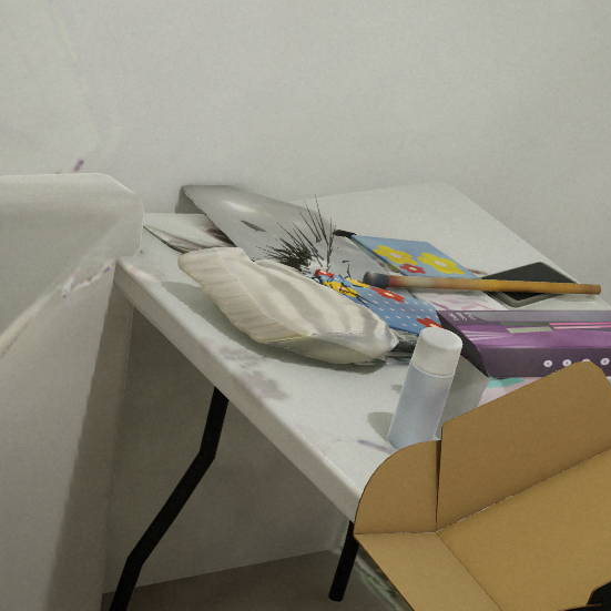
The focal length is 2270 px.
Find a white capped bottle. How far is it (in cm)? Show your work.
Position in the image: (416, 406)
Edges: (403, 383), (446, 397)
Apparent size = sqrt((446 - 403)**2 + (397 - 383)**2) = 45 px
Real size ~ 5.4 cm
Distance = focal length * real size / apparent size = 2270 * 5.4 / 45 = 272.4 cm
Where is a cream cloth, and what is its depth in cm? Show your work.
Position in the image: (316, 318)
Edges: (183, 254), (373, 358)
Apparent size = sqrt((373 - 183)**2 + (358 - 254)**2) = 217 px
Real size ~ 28.3 cm
Distance = focal length * real size / apparent size = 2270 * 28.3 / 217 = 296.0 cm
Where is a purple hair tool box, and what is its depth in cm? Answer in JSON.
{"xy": [556, 344], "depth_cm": 276.2}
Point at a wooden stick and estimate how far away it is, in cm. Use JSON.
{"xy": [455, 284], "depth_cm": 314.6}
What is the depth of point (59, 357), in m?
2.980
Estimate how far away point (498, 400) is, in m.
2.525
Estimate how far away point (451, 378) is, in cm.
268.1
